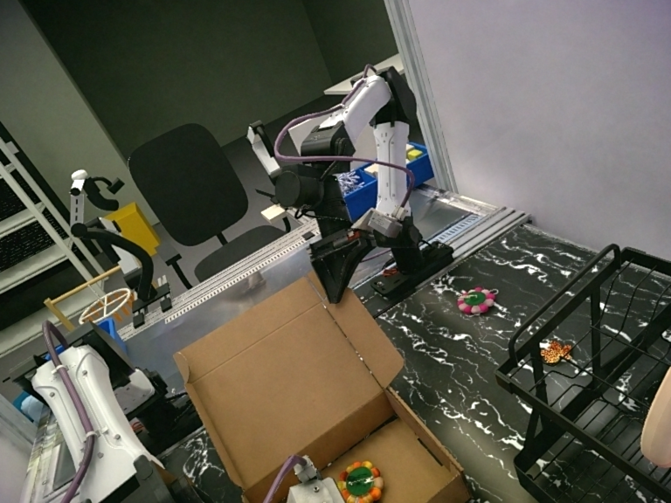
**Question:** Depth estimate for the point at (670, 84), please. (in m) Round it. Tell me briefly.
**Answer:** Estimated at 0.63 m.

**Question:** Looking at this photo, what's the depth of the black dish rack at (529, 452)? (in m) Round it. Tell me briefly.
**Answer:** About 0.52 m from the camera.

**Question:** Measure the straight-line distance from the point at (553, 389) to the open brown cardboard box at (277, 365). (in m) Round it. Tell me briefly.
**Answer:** 0.42 m or so.

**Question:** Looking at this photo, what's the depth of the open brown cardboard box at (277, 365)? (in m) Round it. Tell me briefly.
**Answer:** The camera is 0.71 m from the open brown cardboard box at (277, 365).

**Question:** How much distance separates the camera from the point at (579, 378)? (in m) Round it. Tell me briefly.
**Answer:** I'd estimate 0.65 m.

